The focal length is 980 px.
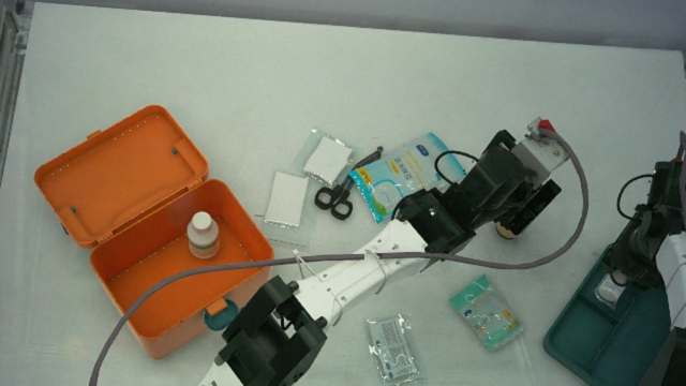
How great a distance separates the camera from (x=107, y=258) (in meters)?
1.382

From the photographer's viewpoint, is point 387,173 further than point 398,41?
No

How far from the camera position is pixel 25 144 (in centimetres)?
152.1

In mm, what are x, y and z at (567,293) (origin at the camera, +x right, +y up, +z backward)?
(344, -153, -1502)

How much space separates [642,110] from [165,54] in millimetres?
799

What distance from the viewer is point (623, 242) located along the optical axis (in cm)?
137.2

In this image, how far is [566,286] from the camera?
1.506 metres

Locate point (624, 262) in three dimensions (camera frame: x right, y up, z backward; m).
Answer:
(0.394, -0.097, -1.373)

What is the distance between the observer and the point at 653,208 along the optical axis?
131.6 cm

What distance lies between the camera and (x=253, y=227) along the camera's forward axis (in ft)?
4.508

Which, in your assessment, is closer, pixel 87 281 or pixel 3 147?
pixel 87 281

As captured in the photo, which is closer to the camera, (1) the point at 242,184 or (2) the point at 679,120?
(1) the point at 242,184

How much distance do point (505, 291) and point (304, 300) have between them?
0.500 meters

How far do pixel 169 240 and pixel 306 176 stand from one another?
23.5cm

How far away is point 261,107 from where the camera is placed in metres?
1.583

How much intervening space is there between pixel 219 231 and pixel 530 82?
0.581 metres

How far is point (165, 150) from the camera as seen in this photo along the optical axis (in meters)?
1.446

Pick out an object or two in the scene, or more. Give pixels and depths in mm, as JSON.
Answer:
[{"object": "black handled scissors", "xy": [333, 204], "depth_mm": 1518}, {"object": "white gauze packet", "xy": [334, 168], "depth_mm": 1536}, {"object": "white bottle", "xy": [198, 242], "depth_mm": 1410}, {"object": "clear plastic packet", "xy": [401, 359], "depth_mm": 1426}, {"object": "small teal packet", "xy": [483, 318], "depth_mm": 1456}]
